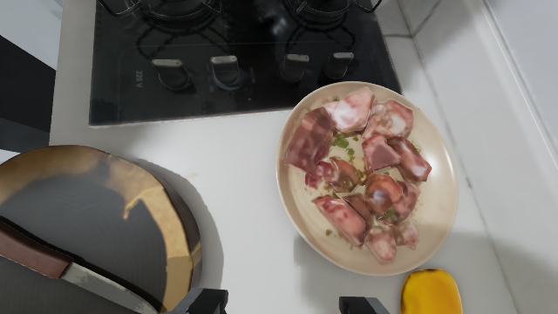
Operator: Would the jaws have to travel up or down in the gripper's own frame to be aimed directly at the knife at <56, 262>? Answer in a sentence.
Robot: For pointing at the knife at <56, 262>, the required vertical shift in the gripper's own frame is down.
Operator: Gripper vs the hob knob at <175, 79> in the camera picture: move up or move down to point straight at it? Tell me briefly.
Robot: Direction: up.
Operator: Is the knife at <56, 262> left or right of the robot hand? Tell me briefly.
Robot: left
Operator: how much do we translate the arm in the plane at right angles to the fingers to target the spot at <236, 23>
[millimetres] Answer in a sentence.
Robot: Shift it 76 mm to the left and 321 mm up.
